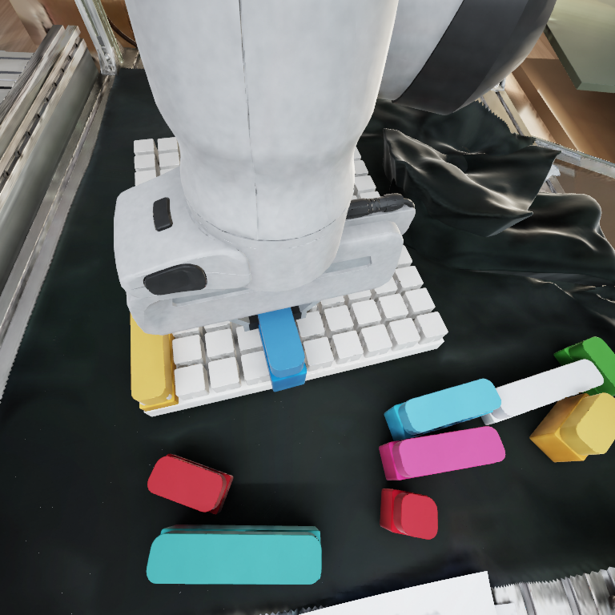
From the camera's point of view, is the point at (x=86, y=315) or the point at (x=162, y=98) farther away?
[A] the point at (x=162, y=98)
[B] the point at (x=86, y=315)
B
Could you check which is nearer to the camera, the point at (x=190, y=265) or the point at (x=220, y=610)?
[A] the point at (x=190, y=265)
[B] the point at (x=220, y=610)
A
Depth of the point at (x=35, y=289) from the viewer?
[A] 19 centimetres
[B] 39 centimetres
[C] 9 centimetres
B
